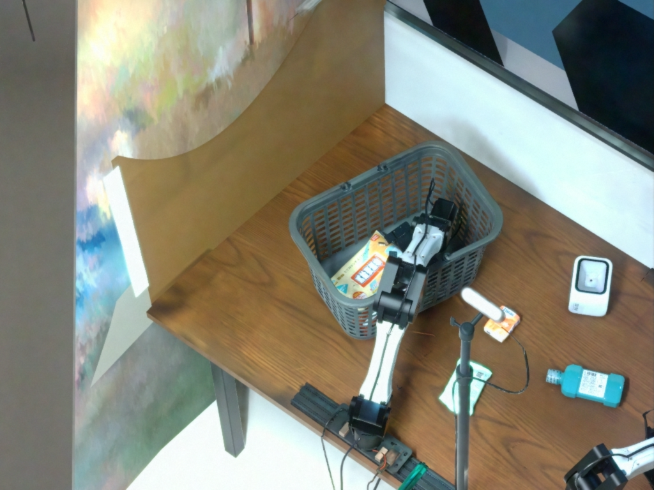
> Camera distance of the grey plastic basket located at 451,263?
(a) 4.05 m (b) 13.75 m (c) 7.46 m (d) 25.33 m
a
> distance camera the teal mouthwash bottle located at 600,386
(a) 4.10 m (b) 2.28 m (c) 1.27 m (d) 0.71 m
a
> Report the depth value at the barcode scanner located at 582,288.
(a) 2.67 m (b) 4.21 m
b
> Find the distance between point 631,142 and the camera.
(a) 13.17 m (b) 8.88 m (c) 5.99 m (d) 4.04 m
d
> What is the Euclidean distance between the teal mouthwash bottle located at 600,386 and the barcode scanner located at 582,288?
(a) 0.54 m (b) 0.25 m (c) 1.18 m
b
